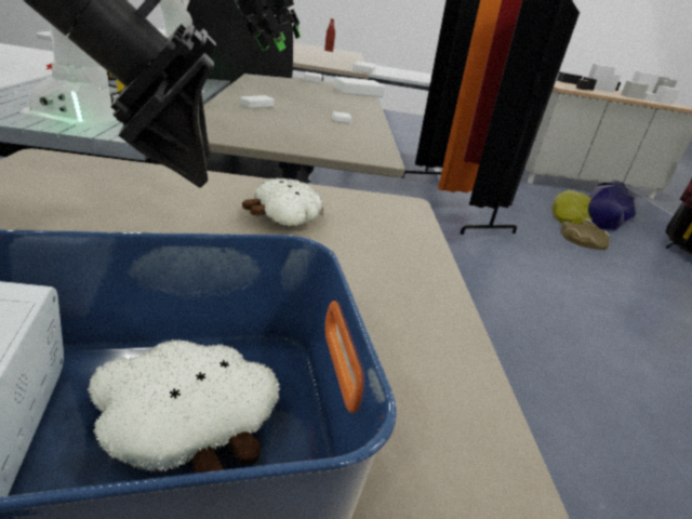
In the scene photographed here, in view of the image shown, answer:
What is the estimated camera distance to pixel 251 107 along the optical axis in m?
1.481

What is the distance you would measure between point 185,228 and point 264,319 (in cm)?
21.6

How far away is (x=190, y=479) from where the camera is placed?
17.0cm

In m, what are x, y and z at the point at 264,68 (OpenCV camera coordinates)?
(-0.365, -0.858, 2.071)

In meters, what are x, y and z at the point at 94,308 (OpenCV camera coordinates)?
(-0.181, 0.035, 0.336)

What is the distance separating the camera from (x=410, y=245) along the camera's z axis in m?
0.575

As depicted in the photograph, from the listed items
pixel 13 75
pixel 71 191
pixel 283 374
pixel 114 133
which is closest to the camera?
pixel 283 374

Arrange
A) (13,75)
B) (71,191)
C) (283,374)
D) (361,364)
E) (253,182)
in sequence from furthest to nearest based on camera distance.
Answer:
(13,75)
(253,182)
(71,191)
(283,374)
(361,364)

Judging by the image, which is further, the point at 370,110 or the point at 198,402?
the point at 370,110

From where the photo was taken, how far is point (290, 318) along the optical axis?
37.5 centimetres

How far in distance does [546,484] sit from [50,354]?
328mm

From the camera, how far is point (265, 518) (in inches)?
7.79

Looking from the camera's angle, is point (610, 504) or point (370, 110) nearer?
point (610, 504)

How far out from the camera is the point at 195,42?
412mm

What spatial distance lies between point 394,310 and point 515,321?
1809 millimetres

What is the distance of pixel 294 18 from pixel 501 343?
1.559 m

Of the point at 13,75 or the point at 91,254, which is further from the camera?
the point at 13,75

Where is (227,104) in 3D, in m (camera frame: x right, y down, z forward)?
(-0.383, -0.504, 1.501)

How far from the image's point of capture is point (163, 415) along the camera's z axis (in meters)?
0.256

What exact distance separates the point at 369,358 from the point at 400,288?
0.812 ft

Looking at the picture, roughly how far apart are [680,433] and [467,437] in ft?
5.811

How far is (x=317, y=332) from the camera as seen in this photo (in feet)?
1.163

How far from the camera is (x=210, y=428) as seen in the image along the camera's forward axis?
0.263m
